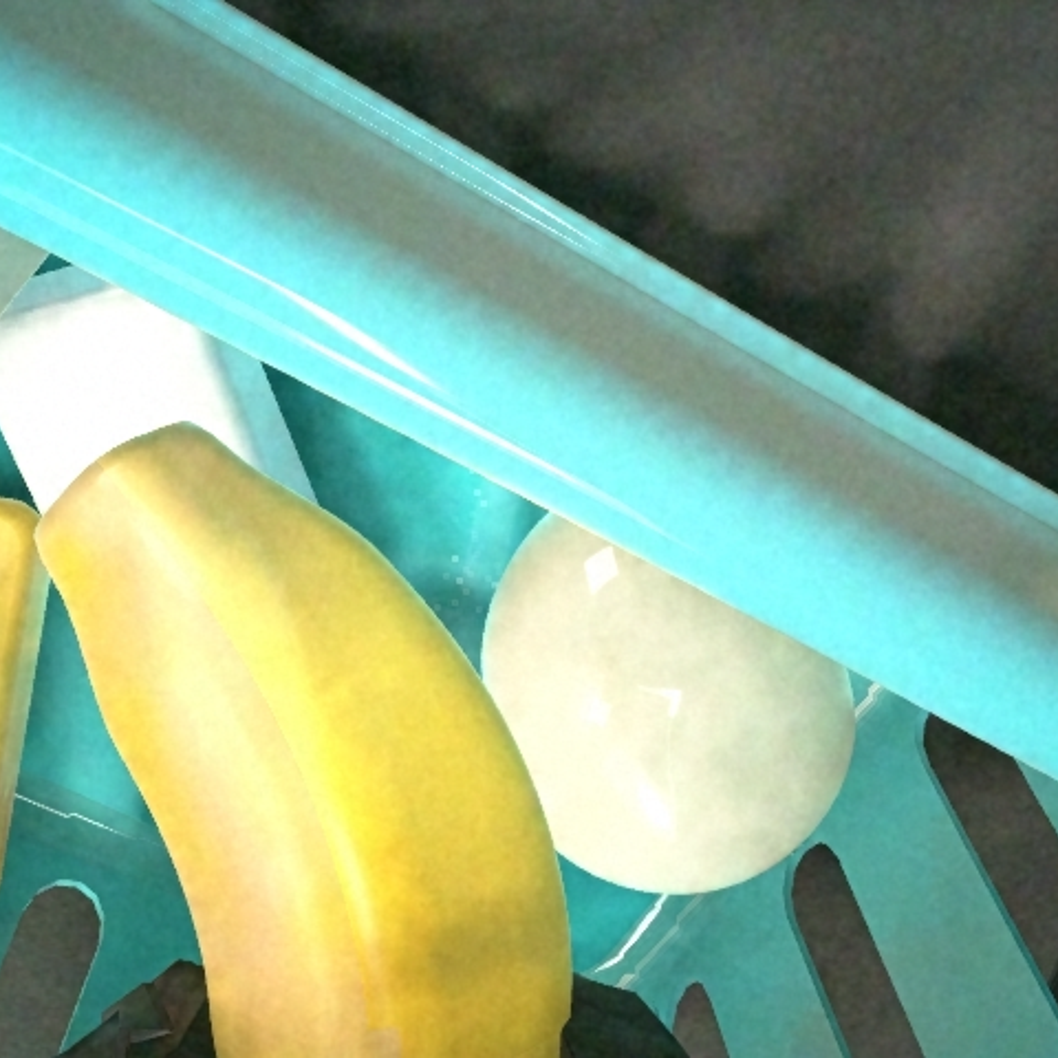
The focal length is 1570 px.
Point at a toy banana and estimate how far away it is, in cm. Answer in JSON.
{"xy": [322, 781], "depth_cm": 11.2}
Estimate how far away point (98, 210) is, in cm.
6.6
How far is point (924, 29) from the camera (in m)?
0.194
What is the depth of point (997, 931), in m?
0.201
